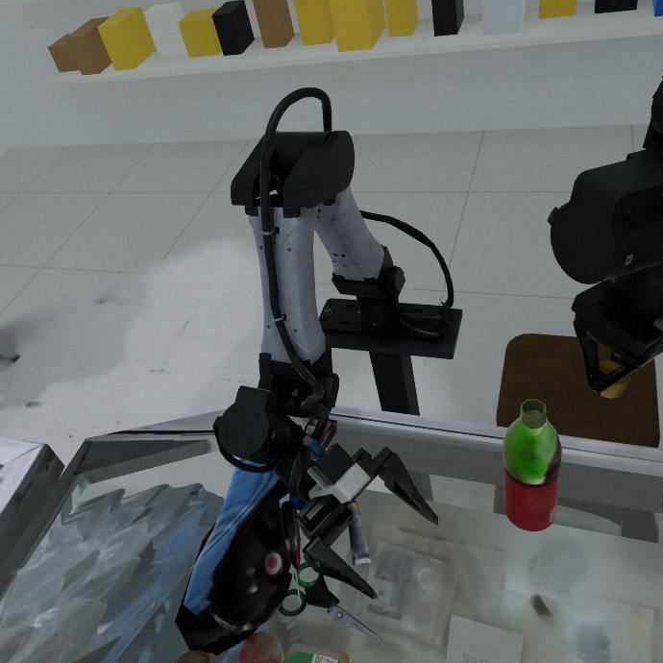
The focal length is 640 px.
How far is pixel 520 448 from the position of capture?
0.66 meters

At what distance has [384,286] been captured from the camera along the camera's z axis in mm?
912

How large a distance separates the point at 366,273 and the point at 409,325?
12.9 centimetres

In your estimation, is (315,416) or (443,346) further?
(443,346)

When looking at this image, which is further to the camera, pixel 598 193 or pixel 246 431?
pixel 246 431

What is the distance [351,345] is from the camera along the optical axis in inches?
39.25

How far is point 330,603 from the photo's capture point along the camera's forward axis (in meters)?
0.72

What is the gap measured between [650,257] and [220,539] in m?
0.55

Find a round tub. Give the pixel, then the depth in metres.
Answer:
[257,651], 0.684 metres

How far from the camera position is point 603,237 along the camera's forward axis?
413 mm

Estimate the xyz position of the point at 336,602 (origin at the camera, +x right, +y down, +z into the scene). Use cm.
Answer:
(0.5, 29.7, 72.2)

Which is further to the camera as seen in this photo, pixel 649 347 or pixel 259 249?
pixel 259 249

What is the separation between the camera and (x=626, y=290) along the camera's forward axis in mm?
502

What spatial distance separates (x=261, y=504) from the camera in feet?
2.59

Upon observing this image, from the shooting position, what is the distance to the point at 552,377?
4.283 ft

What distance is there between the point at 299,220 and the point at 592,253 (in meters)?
0.30

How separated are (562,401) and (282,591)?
744 mm

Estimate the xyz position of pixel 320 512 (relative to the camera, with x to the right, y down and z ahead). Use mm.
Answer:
(-12, 185, 666)
